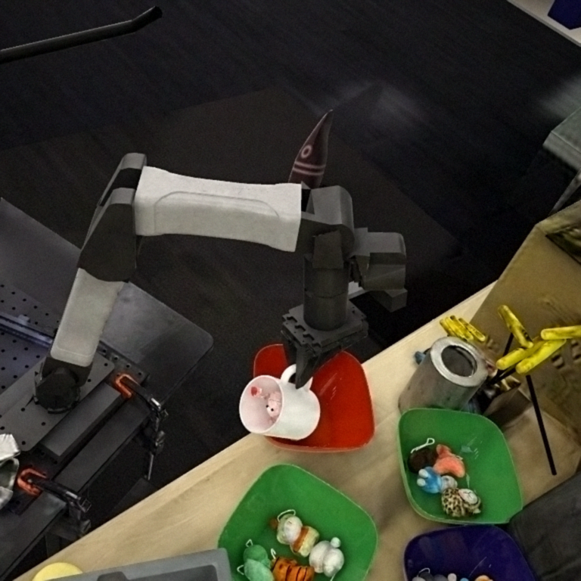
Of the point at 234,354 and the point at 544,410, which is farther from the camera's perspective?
the point at 234,354

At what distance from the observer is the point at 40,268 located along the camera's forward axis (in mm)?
1239

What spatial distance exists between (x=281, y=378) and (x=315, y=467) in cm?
27.0

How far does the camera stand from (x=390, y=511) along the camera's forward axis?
1054 millimetres

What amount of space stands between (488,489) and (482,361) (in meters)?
0.212

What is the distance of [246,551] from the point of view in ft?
3.032

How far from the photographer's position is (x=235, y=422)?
211.2 cm

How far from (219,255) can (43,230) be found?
131.4 cm

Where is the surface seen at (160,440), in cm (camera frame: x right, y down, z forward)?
(-22.2, 25.7, 111.9)

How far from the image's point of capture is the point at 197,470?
1.022 meters

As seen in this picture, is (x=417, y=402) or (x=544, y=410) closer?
(x=417, y=402)

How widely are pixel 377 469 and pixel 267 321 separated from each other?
136.4cm

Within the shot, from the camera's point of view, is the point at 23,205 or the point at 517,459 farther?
the point at 23,205

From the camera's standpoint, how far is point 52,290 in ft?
3.979

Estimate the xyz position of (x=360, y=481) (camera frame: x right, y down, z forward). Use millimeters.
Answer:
(115, 315, 1078)

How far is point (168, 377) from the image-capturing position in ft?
3.763

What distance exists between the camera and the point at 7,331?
111.0cm
